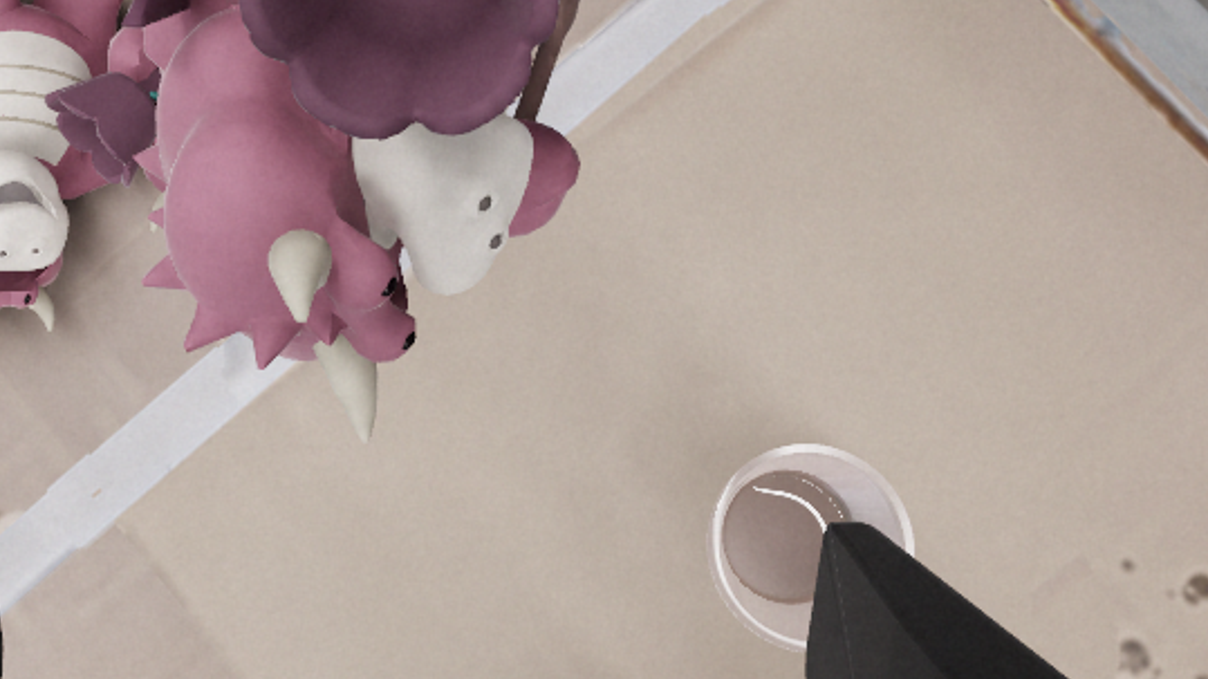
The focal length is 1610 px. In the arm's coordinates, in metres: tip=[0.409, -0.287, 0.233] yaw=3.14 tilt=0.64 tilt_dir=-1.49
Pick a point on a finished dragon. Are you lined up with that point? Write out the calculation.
Finished dragon: pixel (330, 88)
Where the gripper would land if it went straight down: (484, 465)
Offset right in the image ≈ -0.006 m
Offset up in the image ≈ 0.036 m
Image right, in the arm's axes = (cos(yaw), sin(yaw)) = (cos(3.14), sin(3.14)) = (-1.000, 0.002)
Image up, in the arm's axes = (-sin(yaw), cos(yaw)) = (-0.002, -1.000)
Move = offset right * image right + offset up * image up = -0.006 * (-1.000, 0.002) + 0.036 * (-0.002, -1.000) = (0.006, -0.036) m
Target = tip + move = (0.409, -0.287) + (0.006, -0.036) = (0.415, -0.323) m
Length of the move = sqrt(0.006^2 + (-0.036)^2) = 0.036 m
Lined up (within 0.02 m)? 0.036 >= 0.02, so no
